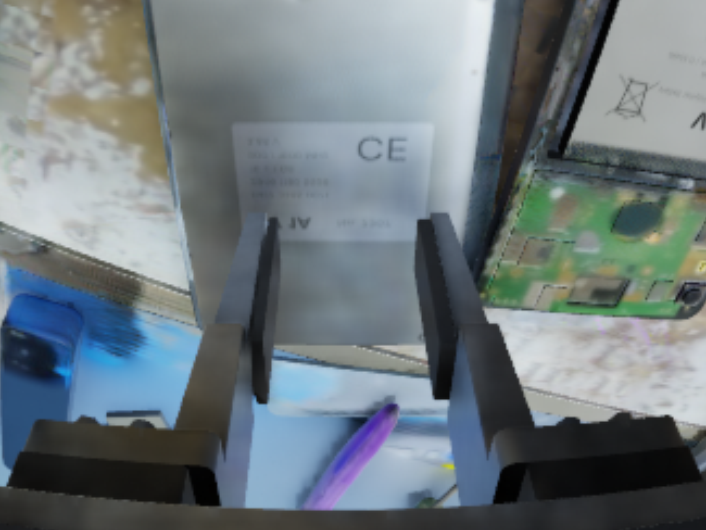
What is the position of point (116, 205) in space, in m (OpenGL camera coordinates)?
(-0.061, 0.015, -0.179)

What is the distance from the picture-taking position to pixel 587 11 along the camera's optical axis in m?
0.136

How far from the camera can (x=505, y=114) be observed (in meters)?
0.159

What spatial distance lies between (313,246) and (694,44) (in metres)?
0.103

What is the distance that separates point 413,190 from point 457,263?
0.106ft

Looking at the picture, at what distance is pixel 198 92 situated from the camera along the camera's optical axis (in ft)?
0.493

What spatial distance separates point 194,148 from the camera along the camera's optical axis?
0.161m

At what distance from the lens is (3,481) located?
0.288m

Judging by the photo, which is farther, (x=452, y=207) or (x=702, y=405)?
(x=702, y=405)

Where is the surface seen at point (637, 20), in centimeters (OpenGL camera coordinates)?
(6.0, 5.0, -13.6)

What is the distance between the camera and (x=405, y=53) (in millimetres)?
145

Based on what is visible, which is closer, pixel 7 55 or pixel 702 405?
pixel 7 55

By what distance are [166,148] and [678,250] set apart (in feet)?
0.443

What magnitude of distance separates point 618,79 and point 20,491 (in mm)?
136

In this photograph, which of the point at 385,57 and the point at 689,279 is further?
the point at 689,279

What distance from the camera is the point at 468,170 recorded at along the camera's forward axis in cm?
16.6

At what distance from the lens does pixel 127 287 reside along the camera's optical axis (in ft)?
0.657
